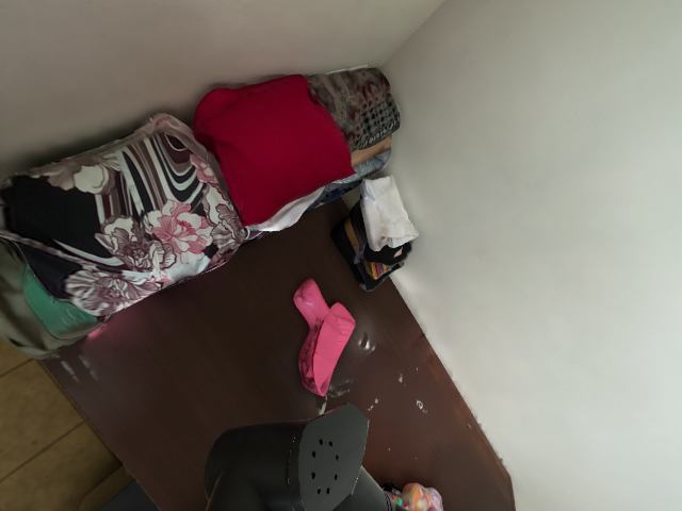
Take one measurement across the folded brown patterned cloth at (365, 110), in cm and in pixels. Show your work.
True span ≈ 18.2 cm
Edges: (338, 70), (384, 139)
Span in pixels = √((384 − 338)² + (139 − 70)²) = 83 px
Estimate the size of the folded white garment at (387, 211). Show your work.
True span ≈ 18.9 cm
Edges: (380, 177), (395, 247)
Span in pixels = √((395 − 380)² + (247 − 177)²) = 72 px
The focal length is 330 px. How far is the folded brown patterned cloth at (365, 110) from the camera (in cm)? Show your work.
Depth = focal length × true span ÷ span in pixels = 330 × 18.2 ÷ 83 = 72.4 cm
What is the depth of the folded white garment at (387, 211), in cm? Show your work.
Depth = focal length × true span ÷ span in pixels = 330 × 18.9 ÷ 72 = 86.6 cm
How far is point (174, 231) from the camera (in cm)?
45.9
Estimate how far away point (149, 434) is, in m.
0.616
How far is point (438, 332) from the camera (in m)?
1.099
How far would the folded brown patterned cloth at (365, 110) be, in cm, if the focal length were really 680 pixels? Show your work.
Depth = focal length × true span ÷ span in pixels = 680 × 18.2 ÷ 83 = 149.1 cm
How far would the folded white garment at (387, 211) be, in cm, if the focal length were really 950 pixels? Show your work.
Depth = focal length × true span ÷ span in pixels = 950 × 18.9 ÷ 72 = 249.4 cm
